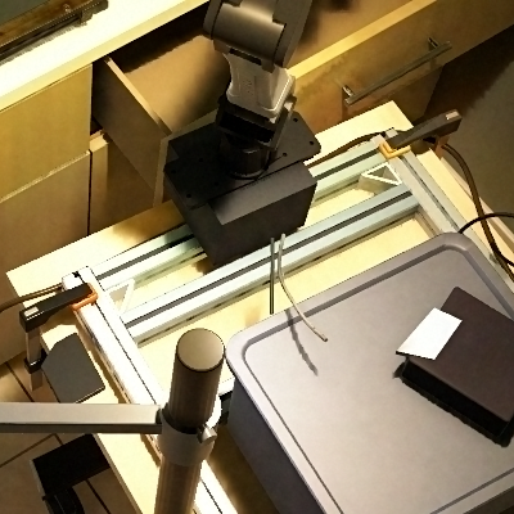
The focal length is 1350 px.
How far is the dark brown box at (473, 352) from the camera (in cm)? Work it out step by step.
True span ≈ 12.2 cm
Edge pixels: (443, 401), (500, 312)
Span in pixels = √((500 - 443)² + (401 - 312)²) = 106 px
Depth = focal length × true span / span in pixels = 1350 × 12.2 / 106 = 155.4 cm
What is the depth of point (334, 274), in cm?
181.7
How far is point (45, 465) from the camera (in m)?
2.376
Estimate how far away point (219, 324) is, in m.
1.776
